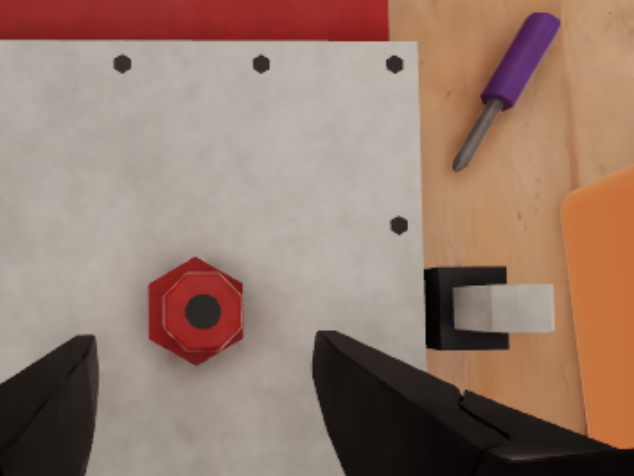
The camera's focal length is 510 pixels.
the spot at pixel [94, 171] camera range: 13.4 centimeters
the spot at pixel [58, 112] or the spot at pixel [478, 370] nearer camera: the spot at pixel [58, 112]
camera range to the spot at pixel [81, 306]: 12.8 centimeters
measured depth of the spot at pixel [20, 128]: 12.9 centimeters
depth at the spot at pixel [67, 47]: 13.6 centimeters
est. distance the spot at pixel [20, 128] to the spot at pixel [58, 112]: 1.2 centimeters
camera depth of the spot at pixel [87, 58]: 13.8 centimeters
